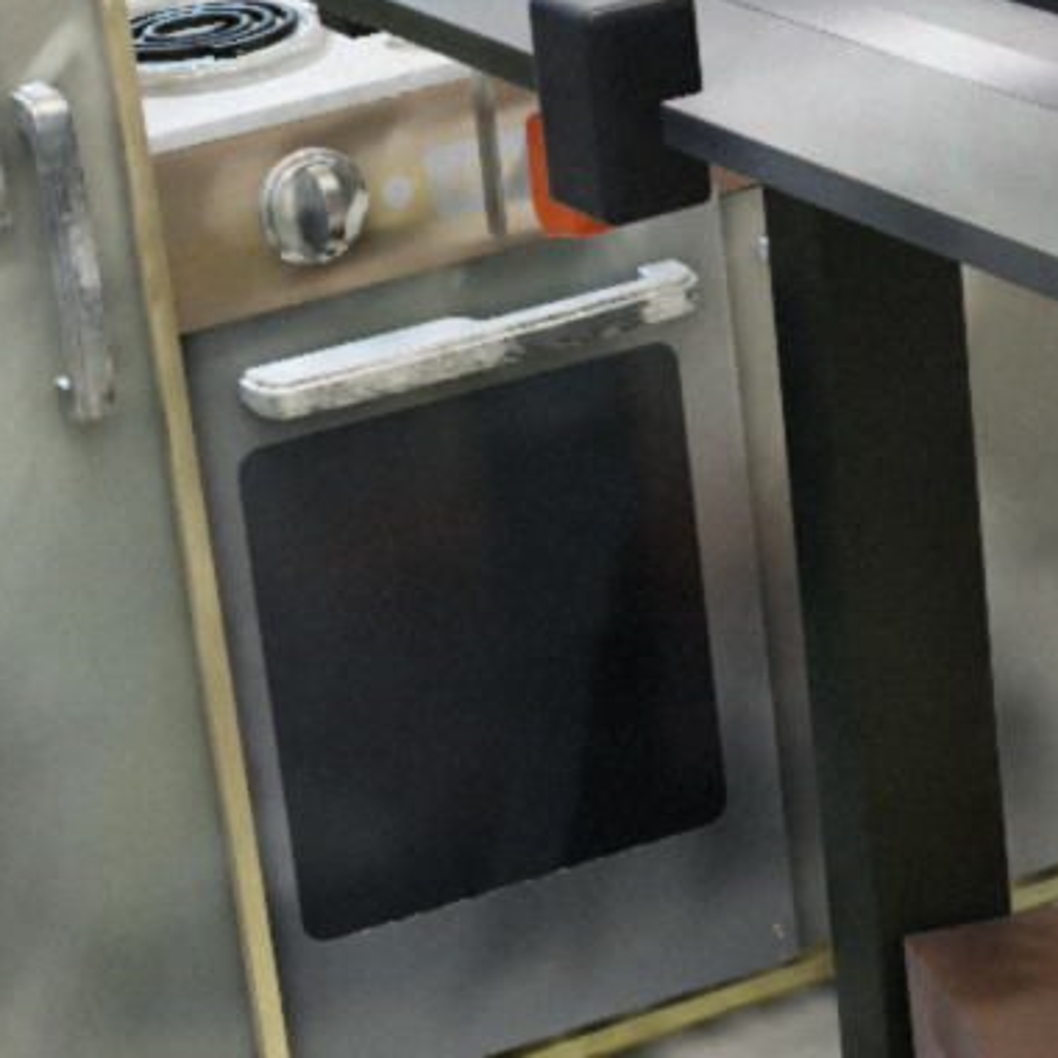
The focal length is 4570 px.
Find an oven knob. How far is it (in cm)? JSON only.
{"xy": [318, 218], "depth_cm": 220.9}
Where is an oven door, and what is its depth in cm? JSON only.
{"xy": [577, 655], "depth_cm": 235.5}
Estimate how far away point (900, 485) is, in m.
2.147
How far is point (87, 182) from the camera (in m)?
2.181
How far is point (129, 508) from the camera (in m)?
2.233
